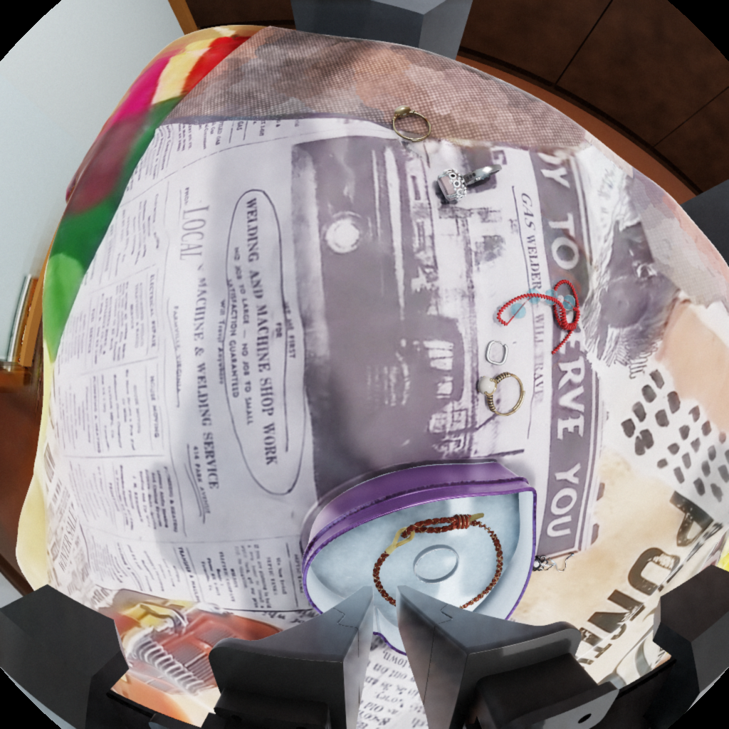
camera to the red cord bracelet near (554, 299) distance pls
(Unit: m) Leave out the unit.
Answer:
0.127
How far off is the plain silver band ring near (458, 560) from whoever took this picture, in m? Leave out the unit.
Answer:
0.124
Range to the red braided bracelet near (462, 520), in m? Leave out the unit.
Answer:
0.122
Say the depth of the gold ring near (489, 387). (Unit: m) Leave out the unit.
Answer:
0.130
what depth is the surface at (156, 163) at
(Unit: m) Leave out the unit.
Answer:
0.132
